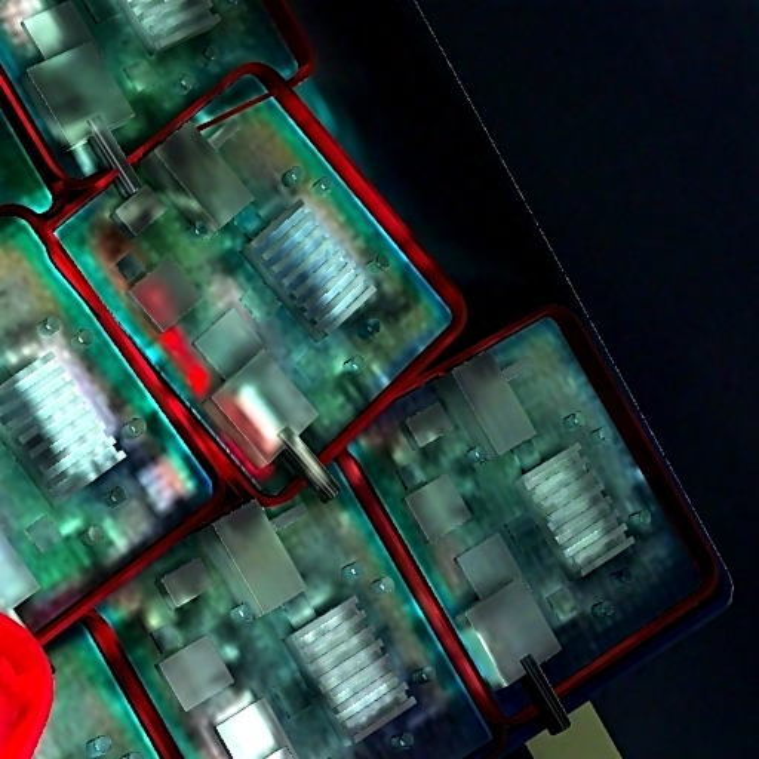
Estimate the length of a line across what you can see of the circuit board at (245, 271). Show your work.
Physical size ≈ 12.1 cm
Endpoints: (148, 154), (362, 410)
Apparent size = sqrt((362 - 148)^2 + (410 - 154)^2) = 334 px
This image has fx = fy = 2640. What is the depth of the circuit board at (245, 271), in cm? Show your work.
Depth = focal length * physical size / apparent size = 2640 * 12.1 / 334 = 95.6 cm
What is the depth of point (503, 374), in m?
0.988
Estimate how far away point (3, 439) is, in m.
0.877
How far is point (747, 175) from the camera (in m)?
1.692
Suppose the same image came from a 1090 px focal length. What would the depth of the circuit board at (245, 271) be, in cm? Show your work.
Depth = focal length * physical size / apparent size = 1090 * 12.1 / 334 = 39.5 cm
